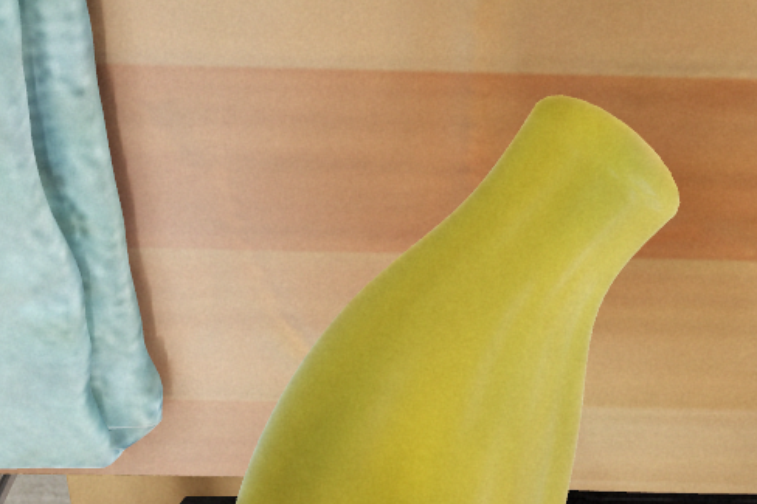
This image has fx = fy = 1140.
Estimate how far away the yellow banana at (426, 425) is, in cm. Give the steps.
Actual span: about 2.5 cm
Edges: (285, 388), (573, 464)
Apparent span = sqrt((573 - 285)^2 + (464 - 388)^2) = 298 px
Distance from the camera = focal length * actual span / apparent span = 1140 * 2.5 / 298 = 9.6 cm
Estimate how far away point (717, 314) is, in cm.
18.6
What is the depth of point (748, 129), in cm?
17.0
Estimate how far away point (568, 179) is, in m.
0.085
